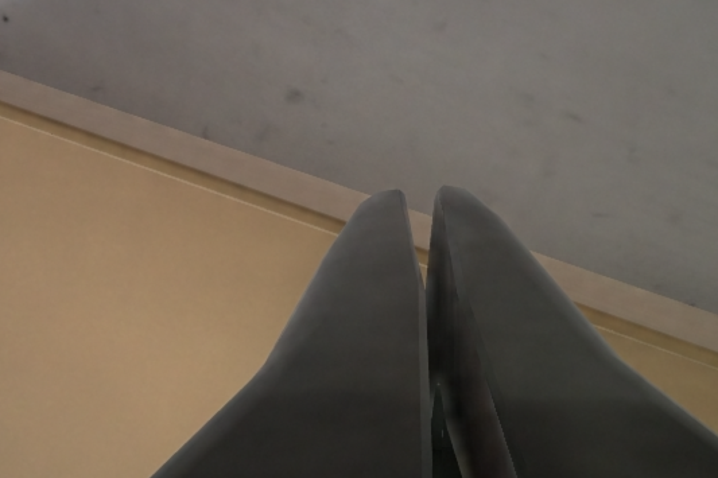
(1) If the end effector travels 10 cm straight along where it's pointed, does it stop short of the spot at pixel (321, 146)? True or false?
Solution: True.
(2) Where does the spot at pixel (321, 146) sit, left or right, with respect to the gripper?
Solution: Left.
